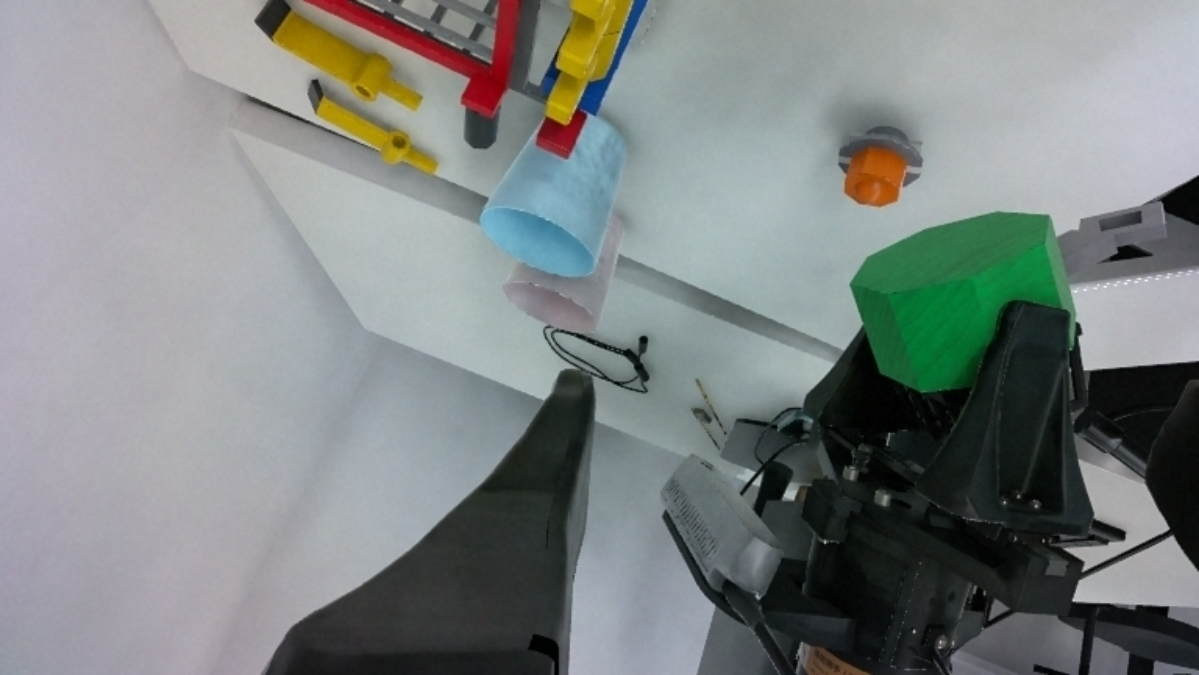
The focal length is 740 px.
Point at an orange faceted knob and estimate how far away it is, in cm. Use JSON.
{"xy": [892, 167], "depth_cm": 35.9}
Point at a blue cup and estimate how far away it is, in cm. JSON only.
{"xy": [547, 202], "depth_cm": 41.5}
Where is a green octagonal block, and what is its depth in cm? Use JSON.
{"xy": [954, 310], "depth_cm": 24.9}
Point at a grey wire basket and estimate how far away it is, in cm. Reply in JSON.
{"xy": [483, 82], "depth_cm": 33.9}
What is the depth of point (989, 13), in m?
0.29
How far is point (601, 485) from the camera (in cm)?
135.1
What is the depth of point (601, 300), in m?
0.53
